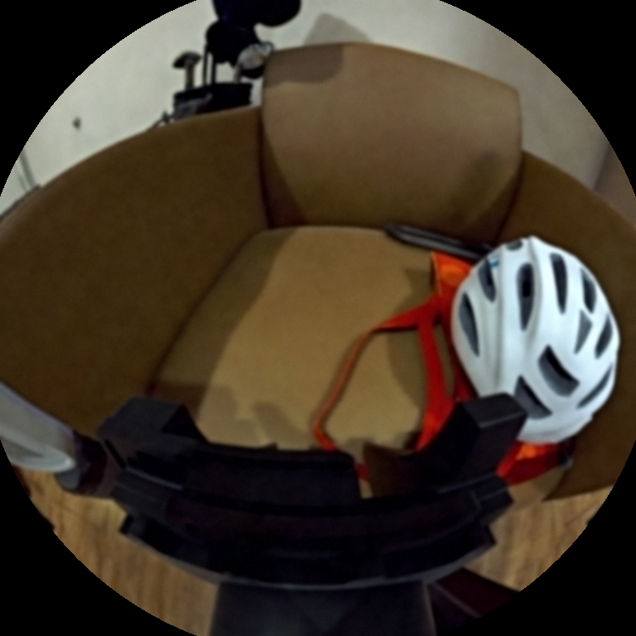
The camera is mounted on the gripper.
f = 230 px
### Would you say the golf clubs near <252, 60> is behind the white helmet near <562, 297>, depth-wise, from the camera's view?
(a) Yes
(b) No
a

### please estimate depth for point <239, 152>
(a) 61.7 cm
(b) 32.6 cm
b

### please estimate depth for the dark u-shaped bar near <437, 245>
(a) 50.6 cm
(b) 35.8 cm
b

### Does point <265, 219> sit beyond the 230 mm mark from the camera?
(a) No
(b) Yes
b

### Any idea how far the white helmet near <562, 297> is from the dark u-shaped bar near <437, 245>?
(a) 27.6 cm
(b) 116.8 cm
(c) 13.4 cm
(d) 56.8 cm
a

